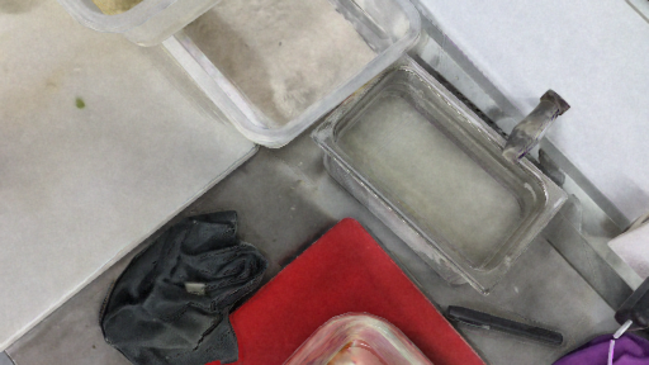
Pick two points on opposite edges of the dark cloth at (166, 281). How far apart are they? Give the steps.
Real span ~ 13.0 cm
Edges: (125, 268), (234, 303)
Apparent span = sqrt((234 - 125)**2 + (303 - 268)**2) = 114 px
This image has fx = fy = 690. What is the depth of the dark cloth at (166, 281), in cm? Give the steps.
Depth = focal length * real span / apparent span = 690 * 13.0 / 114 = 78.7 cm
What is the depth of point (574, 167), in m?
0.797
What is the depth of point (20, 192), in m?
0.766
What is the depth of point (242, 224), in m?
0.814
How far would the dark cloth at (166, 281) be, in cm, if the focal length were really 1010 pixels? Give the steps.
Depth = focal length * real span / apparent span = 1010 * 13.0 / 114 = 115.2 cm
